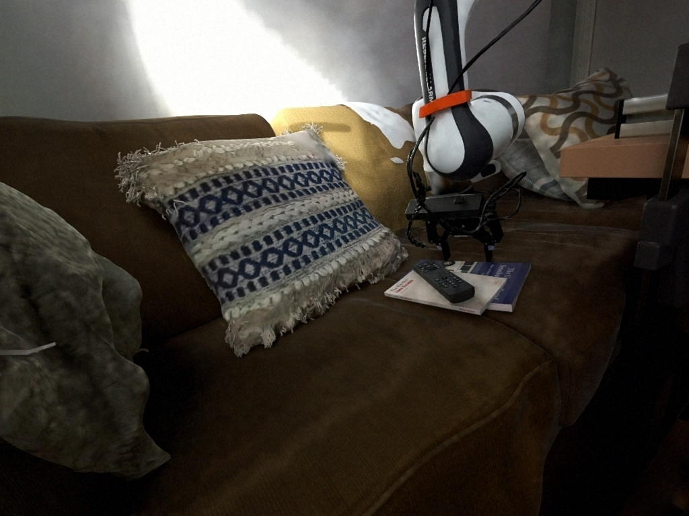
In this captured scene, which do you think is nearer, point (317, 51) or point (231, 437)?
point (231, 437)

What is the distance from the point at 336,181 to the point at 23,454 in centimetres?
68.2

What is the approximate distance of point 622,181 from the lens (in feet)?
1.12

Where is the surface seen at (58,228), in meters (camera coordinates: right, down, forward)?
(-0.321, -0.034, 0.367)

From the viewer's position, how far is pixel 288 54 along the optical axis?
1145 millimetres

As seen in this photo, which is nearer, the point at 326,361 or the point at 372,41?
the point at 326,361

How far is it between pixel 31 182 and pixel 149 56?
526 mm

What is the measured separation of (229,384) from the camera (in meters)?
0.48

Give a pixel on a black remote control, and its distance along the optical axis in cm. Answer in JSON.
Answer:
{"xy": [437, 272], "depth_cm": 62.5}

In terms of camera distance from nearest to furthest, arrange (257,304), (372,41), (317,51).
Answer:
(257,304), (317,51), (372,41)

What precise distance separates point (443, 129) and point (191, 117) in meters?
0.65

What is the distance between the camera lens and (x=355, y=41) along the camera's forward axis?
1308 millimetres

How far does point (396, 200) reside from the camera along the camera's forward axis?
1.02 meters

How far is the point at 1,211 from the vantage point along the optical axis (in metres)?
0.30

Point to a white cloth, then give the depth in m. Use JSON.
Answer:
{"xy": [382, 119], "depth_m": 1.074}

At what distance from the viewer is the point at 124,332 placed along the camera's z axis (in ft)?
1.39

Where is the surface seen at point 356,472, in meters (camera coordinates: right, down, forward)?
(0.011, 0.201, 0.305)

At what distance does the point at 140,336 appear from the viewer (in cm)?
44.3

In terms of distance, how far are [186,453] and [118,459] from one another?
0.224ft
